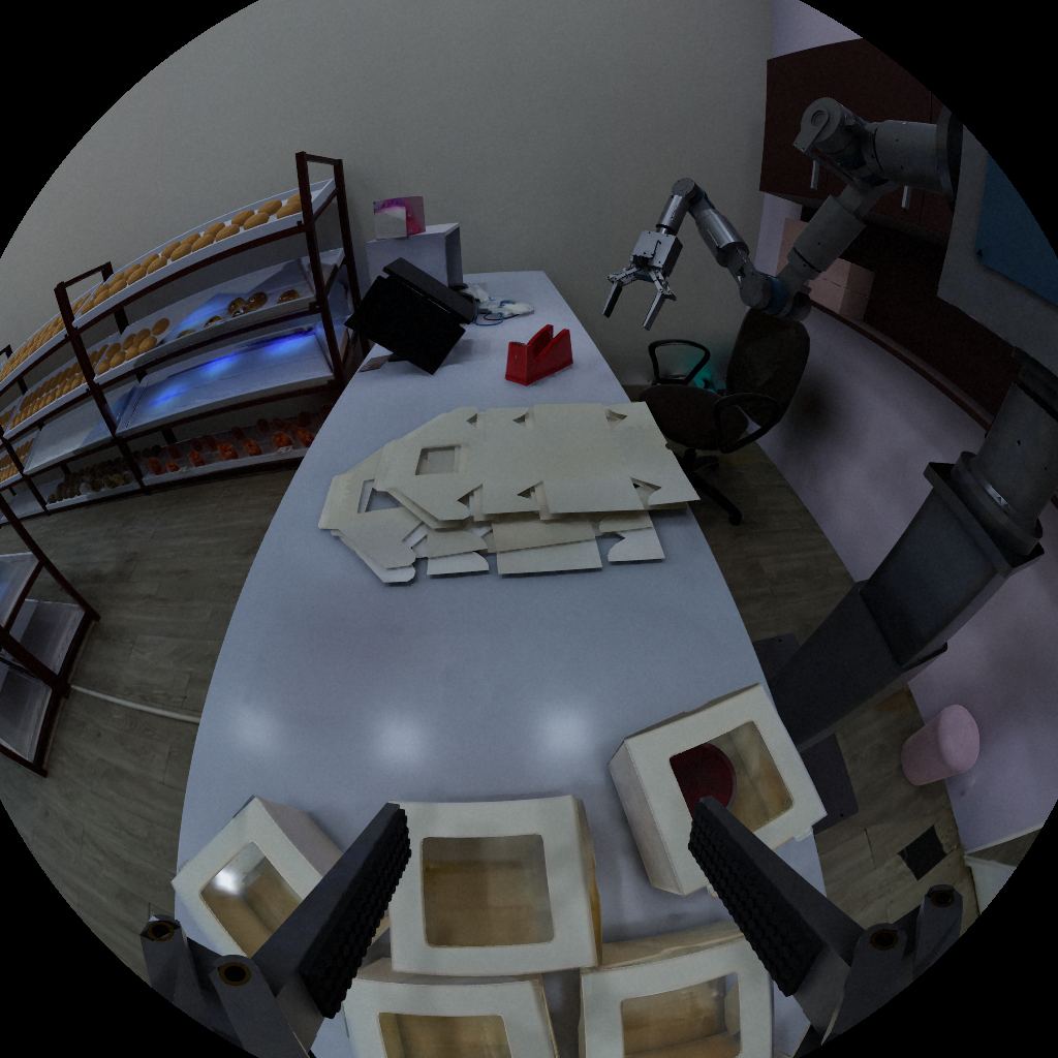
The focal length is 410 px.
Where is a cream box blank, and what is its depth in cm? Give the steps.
Location: (601, 469)
Edges: (390, 466), (672, 451)
Apparent size = sqrt((672 - 390)**2 + (466 - 451)**2) = 282 px
Actual size ~ 44.2 cm
Depth = focal length * actual size / apparent size = 410 * 44.2 / 282 = 64.3 cm
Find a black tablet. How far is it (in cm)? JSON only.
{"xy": [430, 323], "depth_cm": 87.1}
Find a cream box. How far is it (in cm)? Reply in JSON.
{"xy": [495, 908], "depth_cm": 17.9}
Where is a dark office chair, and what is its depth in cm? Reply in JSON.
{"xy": [684, 417], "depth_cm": 147.2}
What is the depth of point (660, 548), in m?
0.502
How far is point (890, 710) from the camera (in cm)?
103.2
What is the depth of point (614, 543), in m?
0.519
